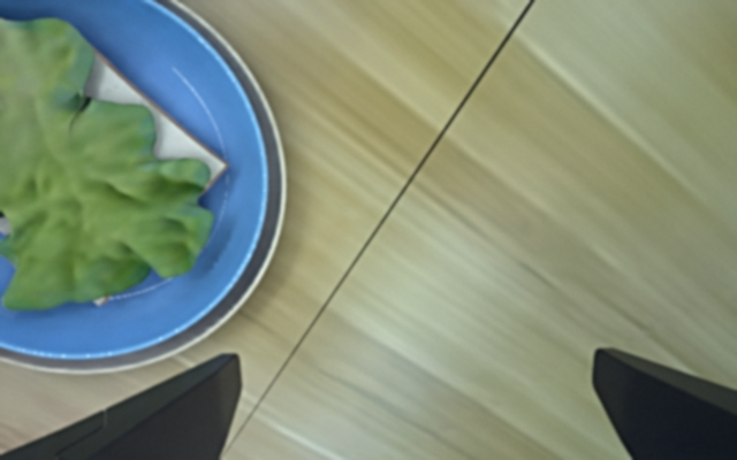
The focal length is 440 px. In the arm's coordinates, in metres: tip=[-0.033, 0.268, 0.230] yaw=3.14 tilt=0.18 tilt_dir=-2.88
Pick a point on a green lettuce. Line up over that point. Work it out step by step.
Green lettuce: at (131, 220)
Where the gripper would land: (343, 241)
Gap right in the picture ≈ -0.115 m
Gap up in the picture ≈ 0.024 m
Picture right, in the arm's axes = (cos(yaw), sin(yaw)) = (cos(3.14), sin(3.14)) = (-1.000, 0.002)
Picture up, in the arm's axes = (-sin(yaw), cos(yaw)) = (-0.002, -1.000)
Move = gap right × picture right + gap up × picture up = -0.115 × (-1.000, 0.002) + 0.024 × (-0.002, -1.000) = (0.115, -0.024) m
Goal = tip + move = (-0.033, 0.268) + (0.115, -0.024) = (0.082, 0.244) m
Length of the move = √(0.115² + (-0.024)²) = 0.117 m
Already lined up (within 0.02 m)? 0.117 ≥ 0.02, so no
